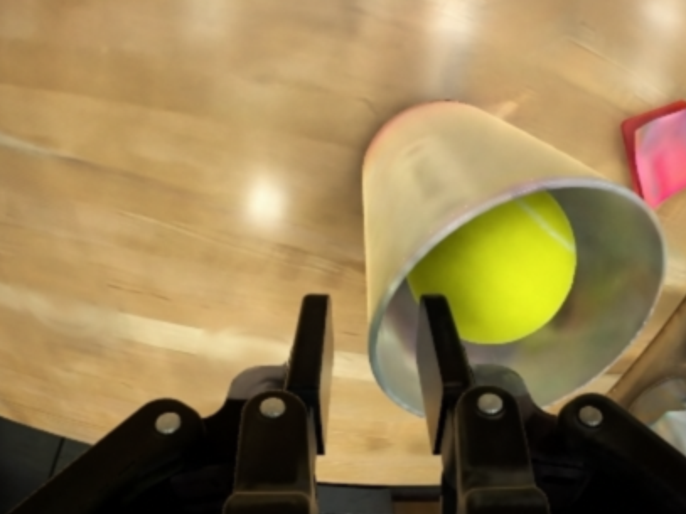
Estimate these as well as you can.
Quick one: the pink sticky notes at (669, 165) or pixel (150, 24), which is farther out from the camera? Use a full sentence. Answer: Of pixel (150, 24) and the pink sticky notes at (669, 165), the one farther from the camera is the pink sticky notes at (669, 165).
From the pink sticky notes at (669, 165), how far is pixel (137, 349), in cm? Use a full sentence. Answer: The distance from the pink sticky notes at (669, 165) to pixel (137, 349) is 37.7 centimeters.
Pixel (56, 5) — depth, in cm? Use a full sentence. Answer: Looking through the camera, pixel (56, 5) is about 15.8 centimeters away.
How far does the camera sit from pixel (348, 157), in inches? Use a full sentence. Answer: Pixel (348, 157) lies at roughly 8.6 inches from the camera.
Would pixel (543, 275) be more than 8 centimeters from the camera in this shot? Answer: Yes.
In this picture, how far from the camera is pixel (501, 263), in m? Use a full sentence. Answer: The range from the camera to pixel (501, 263) is 0.127 meters.
